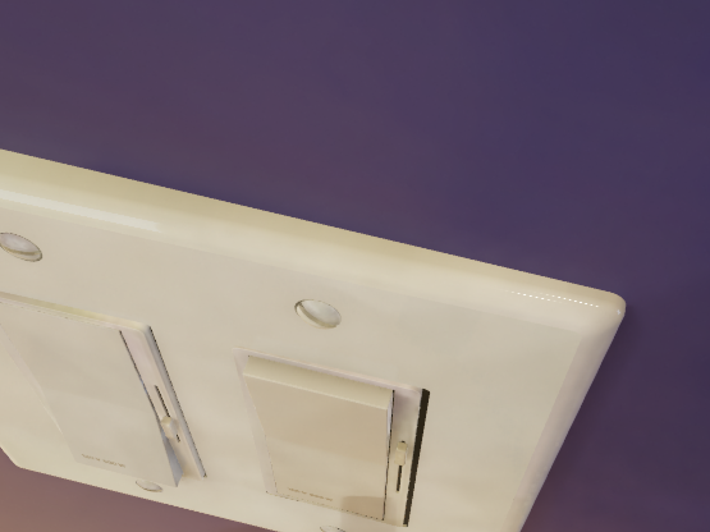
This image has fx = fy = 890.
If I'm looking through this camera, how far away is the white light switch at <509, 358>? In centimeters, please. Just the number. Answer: 12.4
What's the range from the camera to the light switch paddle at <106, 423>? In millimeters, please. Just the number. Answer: 179
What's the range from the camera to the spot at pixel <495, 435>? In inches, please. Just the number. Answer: 5.7
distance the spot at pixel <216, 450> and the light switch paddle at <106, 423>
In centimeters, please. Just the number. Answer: 2.2
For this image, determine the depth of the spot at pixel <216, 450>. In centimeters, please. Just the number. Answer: 18.3
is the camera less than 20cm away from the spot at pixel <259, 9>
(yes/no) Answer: yes
